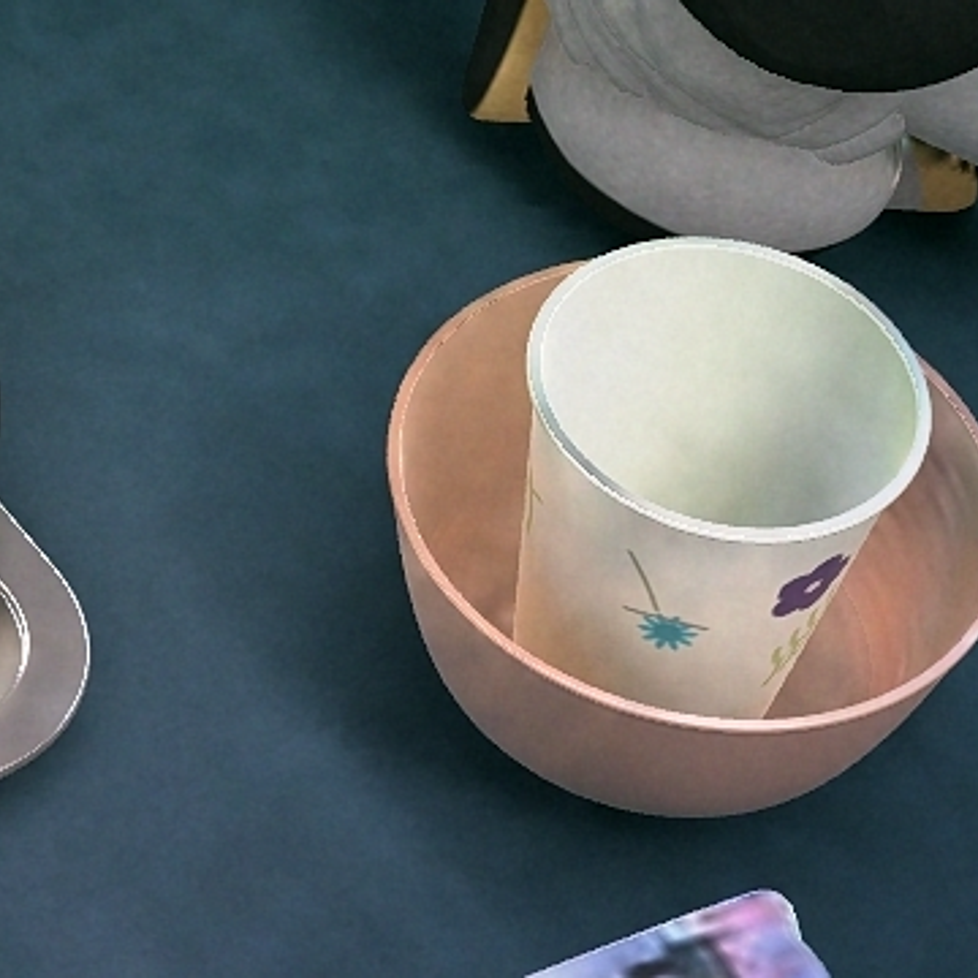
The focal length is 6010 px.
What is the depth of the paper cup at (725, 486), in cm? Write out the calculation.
True size ≈ 6.9 cm
Edge pixels: (527, 387), (858, 553)
Apparent size = √((858 - 527)² + (553 - 387)²) = 370 px
Depth = focal length × true size / apparent size = 6010 × 6.9 / 370 = 112.1 cm
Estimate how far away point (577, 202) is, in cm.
126.3
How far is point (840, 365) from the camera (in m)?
1.140
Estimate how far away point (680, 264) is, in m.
1.138
